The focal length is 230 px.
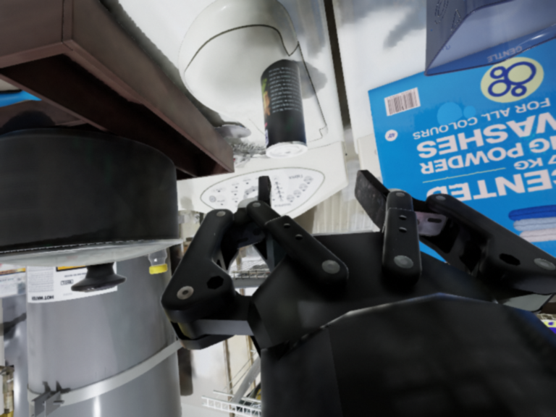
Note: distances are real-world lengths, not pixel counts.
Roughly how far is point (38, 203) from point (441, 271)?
299 mm

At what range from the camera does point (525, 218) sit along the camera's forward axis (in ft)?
0.80

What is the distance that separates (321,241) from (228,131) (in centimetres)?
33.6

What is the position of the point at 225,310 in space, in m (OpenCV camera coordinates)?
(-0.018, 0.036, 0.080)

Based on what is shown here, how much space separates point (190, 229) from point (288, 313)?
1179 millimetres

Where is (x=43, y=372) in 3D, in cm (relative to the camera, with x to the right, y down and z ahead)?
(-74.1, 51.7, 71.8)

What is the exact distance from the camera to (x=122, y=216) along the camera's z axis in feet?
0.76

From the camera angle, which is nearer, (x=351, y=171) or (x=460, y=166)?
(x=460, y=166)

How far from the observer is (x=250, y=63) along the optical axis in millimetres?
218

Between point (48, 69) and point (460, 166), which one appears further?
point (460, 166)

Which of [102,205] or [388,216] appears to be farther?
[102,205]

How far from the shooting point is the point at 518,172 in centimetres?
24.8

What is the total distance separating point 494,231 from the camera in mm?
95

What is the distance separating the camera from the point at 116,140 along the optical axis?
0.790 ft

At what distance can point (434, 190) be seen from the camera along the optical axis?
28.3 centimetres

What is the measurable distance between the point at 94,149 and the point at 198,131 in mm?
110

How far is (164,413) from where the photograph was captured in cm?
86.6
